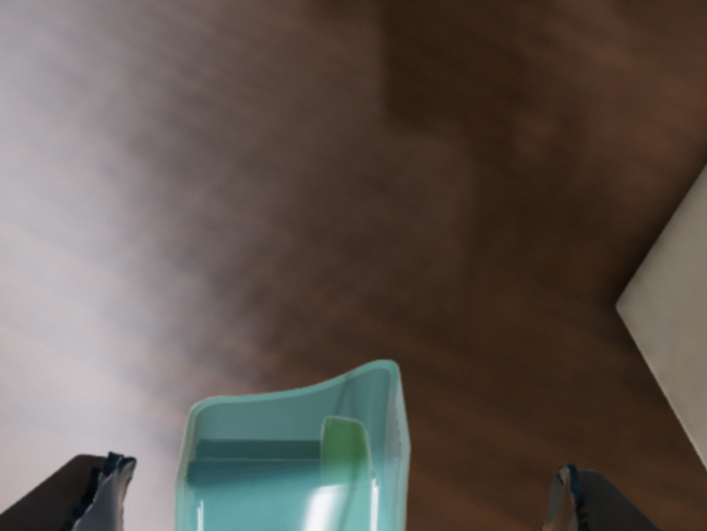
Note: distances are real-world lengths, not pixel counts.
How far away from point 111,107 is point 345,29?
0.128 ft

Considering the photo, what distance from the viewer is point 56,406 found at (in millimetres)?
180

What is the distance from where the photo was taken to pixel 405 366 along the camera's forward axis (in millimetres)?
177

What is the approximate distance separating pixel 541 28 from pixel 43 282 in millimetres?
92

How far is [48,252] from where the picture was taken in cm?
16.6

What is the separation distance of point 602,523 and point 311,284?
0.094 metres

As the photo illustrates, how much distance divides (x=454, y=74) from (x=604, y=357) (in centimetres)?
5.9

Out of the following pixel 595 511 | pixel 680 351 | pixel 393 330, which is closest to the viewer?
pixel 595 511

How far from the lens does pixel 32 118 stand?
0.156 m

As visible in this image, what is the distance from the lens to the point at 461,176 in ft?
0.530

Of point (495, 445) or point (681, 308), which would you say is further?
point (495, 445)

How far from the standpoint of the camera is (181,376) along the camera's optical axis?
0.177 m

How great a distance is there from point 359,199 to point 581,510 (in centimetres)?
8.8

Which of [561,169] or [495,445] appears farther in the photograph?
[495,445]

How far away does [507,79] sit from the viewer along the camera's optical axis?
0.155 m

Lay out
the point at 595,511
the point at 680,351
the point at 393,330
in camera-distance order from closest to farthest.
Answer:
the point at 595,511 < the point at 680,351 < the point at 393,330

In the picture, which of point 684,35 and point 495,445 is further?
point 495,445

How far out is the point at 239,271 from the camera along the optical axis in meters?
0.168

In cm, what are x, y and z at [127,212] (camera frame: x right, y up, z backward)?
(-3.7, 0.9, -16.3)

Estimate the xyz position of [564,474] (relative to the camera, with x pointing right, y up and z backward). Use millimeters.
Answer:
(19, -19, -91)

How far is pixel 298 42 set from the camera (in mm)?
151

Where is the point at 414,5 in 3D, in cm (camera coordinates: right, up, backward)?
(0.9, 3.9, -14.9)

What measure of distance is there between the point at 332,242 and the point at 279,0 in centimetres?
4.1
